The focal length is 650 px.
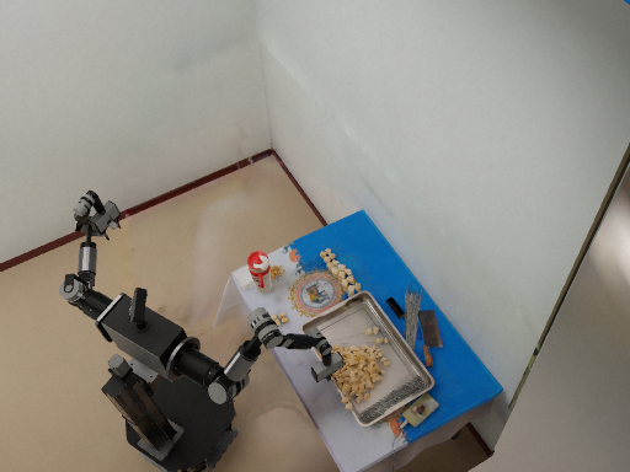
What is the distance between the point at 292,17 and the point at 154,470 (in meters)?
2.556

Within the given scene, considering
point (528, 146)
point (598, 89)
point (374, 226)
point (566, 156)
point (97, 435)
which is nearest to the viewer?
point (598, 89)

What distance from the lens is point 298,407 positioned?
3.794m

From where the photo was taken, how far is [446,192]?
103.40 inches

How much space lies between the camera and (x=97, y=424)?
12.515 feet

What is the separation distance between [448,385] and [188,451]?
4.515 feet

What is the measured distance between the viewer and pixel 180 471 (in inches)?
142.67

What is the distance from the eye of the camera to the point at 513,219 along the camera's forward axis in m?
2.251

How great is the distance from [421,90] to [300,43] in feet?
3.751

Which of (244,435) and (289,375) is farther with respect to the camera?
(244,435)

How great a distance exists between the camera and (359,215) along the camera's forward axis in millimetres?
3589

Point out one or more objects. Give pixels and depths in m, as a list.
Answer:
- steel tray (346,318): 3.216 m
- cleaver (431,338): 3.120 m

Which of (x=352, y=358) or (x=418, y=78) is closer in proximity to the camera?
(x=418, y=78)

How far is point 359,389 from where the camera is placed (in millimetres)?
2965

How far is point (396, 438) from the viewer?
2.861 metres

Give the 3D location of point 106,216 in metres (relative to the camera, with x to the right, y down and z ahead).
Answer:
(-0.989, -0.090, 3.102)

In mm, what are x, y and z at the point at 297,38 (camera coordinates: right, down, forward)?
(-93, -1026, 3397)

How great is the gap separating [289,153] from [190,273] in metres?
1.068
